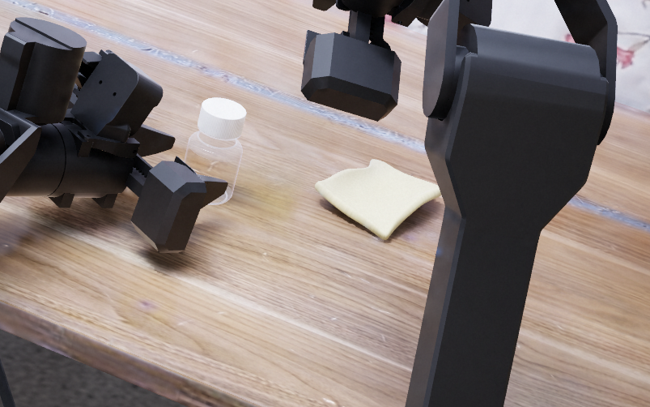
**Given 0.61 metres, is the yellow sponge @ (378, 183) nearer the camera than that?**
No

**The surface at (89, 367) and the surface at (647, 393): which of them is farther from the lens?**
Measured from the camera, the farther of the surface at (89, 367) and the surface at (647, 393) is the surface at (89, 367).

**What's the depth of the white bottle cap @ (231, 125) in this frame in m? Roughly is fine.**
Relative to the camera, the white bottle cap @ (231, 125) sits at a depth of 1.3 metres.

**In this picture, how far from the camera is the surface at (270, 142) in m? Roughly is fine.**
The estimated depth of the surface at (270, 142) from the camera is 1.5 metres.

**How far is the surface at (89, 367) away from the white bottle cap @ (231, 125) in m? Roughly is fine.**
distance from the surface at (89, 367) to the white bottle cap @ (231, 125) is roughly 1.3 metres

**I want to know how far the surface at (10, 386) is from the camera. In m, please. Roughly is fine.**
Measured from the camera, the surface at (10, 386) is 2.5 metres away.

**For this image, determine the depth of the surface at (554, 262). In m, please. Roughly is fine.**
The camera sees the surface at (554, 262) at a depth of 1.4 metres.

